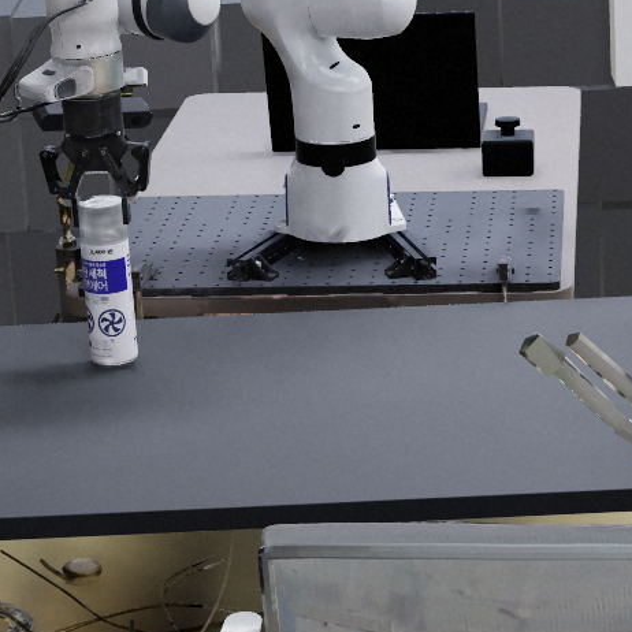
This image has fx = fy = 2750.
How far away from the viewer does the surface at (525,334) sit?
about 3.54 m
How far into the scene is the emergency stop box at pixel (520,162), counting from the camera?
about 4.24 m
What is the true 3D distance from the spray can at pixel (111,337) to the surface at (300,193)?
about 0.45 m
